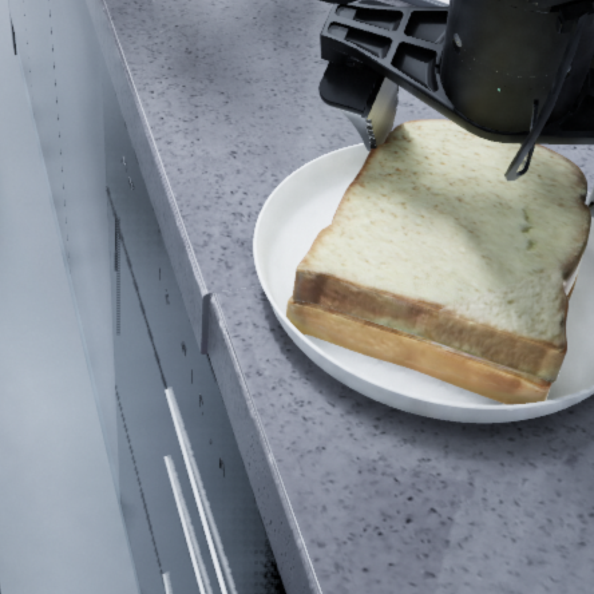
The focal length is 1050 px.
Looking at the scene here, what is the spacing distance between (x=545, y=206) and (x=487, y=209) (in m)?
0.027

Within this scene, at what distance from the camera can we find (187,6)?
0.672 metres

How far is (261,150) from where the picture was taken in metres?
0.563

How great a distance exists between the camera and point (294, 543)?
15.43 inches

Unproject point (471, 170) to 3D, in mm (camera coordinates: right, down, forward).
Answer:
(81, -60, 496)

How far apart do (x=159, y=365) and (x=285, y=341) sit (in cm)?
30.6

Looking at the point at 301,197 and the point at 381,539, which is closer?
the point at 381,539

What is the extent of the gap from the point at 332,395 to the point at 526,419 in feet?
0.262

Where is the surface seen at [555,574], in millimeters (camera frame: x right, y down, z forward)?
(92, 99, 390)

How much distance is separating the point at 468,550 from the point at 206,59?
351 millimetres

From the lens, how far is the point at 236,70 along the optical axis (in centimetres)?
61.9

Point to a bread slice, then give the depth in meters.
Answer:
(452, 206), 0.475 meters

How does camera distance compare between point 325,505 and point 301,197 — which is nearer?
point 325,505

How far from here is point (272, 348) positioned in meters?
0.458

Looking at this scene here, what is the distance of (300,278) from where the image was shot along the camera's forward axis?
440mm

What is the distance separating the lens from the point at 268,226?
491 mm

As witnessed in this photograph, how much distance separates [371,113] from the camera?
459mm
